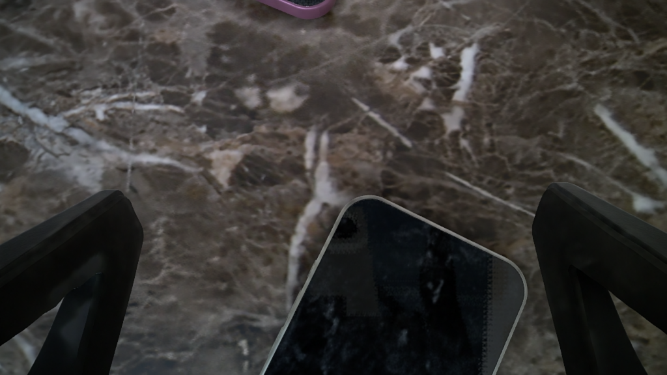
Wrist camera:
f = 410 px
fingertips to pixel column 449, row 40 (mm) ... 111
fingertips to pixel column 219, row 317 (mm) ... 83
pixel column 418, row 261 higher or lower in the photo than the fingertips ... lower
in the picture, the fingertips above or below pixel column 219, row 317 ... above
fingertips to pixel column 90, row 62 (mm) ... 136
